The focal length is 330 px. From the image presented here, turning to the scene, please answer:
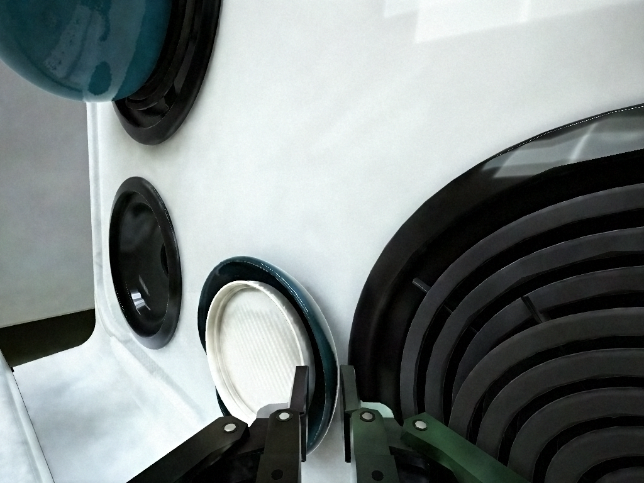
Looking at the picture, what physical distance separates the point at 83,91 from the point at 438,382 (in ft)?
1.038

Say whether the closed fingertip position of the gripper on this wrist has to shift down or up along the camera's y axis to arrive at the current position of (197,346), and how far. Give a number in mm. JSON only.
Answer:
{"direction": "down", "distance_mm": 26}

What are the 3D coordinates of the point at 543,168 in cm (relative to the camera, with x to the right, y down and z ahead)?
(7.6, -2.5, 11.5)

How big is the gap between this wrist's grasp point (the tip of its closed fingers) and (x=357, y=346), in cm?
2.6

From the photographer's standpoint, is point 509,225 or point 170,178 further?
point 170,178

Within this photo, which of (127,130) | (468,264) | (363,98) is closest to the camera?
(468,264)

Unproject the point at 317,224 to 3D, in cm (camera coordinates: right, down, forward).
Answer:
(-0.2, -1.0, 19.4)

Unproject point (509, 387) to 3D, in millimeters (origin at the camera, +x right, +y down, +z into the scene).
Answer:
(66, 51, 117)

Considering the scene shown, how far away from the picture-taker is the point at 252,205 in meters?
0.232

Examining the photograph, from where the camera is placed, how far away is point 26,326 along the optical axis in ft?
2.490

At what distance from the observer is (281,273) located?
0.183 meters

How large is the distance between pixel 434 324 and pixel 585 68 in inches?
4.73

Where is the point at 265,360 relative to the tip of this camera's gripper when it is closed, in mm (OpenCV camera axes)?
(-36, 4, 44)

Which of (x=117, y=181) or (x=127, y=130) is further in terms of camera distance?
(x=117, y=181)

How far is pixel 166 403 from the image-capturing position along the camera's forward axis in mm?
346

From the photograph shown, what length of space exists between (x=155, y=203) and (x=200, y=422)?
20.9 centimetres

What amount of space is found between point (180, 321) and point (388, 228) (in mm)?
247

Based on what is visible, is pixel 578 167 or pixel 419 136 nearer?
pixel 578 167

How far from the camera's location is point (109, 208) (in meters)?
0.426

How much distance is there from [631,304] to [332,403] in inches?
5.27

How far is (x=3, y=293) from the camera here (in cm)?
57.3

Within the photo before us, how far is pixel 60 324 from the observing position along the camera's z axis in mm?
781

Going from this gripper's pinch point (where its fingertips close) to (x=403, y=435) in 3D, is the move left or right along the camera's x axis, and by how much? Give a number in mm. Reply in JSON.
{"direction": "right", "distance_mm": 26}

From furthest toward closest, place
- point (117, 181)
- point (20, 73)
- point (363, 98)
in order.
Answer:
point (117, 181) → point (20, 73) → point (363, 98)

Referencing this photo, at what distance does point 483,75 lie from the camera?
13.0 centimetres

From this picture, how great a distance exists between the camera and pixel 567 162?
0.361ft
